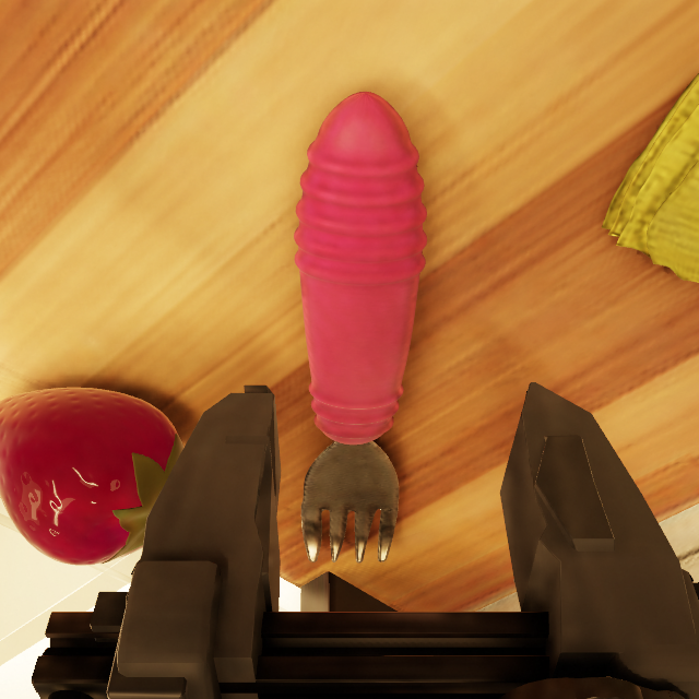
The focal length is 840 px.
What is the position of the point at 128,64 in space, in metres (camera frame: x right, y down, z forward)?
(-0.037, -0.048, 0.142)

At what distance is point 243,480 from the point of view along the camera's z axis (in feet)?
0.401

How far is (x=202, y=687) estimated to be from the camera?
10.1 cm

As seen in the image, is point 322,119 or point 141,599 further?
point 322,119

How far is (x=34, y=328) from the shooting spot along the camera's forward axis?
0.593 feet

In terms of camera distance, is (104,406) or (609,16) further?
(104,406)

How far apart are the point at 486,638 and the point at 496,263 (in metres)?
0.081

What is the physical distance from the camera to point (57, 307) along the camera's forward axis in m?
0.177

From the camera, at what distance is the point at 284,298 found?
0.176 m

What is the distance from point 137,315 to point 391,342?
56 millimetres

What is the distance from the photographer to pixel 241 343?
0.184 metres

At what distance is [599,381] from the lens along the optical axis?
0.634 feet

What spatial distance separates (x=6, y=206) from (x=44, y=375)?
0.147 feet

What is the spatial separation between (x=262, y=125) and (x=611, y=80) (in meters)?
0.061

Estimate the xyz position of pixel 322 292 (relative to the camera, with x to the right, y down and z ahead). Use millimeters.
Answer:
(-5, -11, 156)

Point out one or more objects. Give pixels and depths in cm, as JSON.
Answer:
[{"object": "fork", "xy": [362, 227], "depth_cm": 14.6}]

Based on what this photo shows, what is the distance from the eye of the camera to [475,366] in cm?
19.0

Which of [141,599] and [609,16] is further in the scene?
[609,16]
